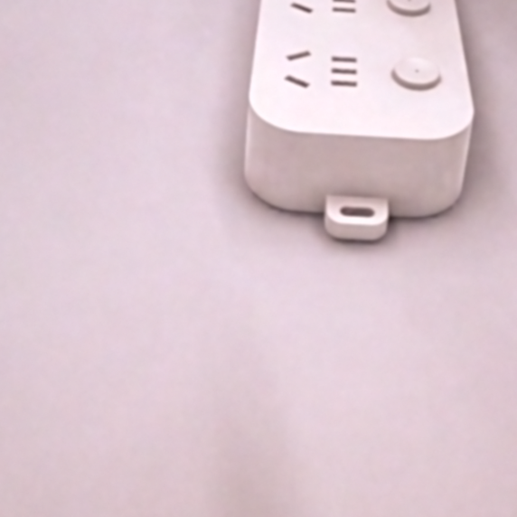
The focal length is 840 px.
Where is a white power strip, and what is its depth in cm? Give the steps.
Pixel: (348, 79)
Opposite edges: (256, 32), (464, 58)
Span in pixels = √((464 − 256)² + (58 − 32)²) = 210 px
Real span ≈ 6.7 cm
Distance = focal length × real span / span in pixels = 840 × 6.7 / 210 = 26.8 cm
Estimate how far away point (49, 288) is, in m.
0.23
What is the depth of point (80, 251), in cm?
24.0
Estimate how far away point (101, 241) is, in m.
0.24
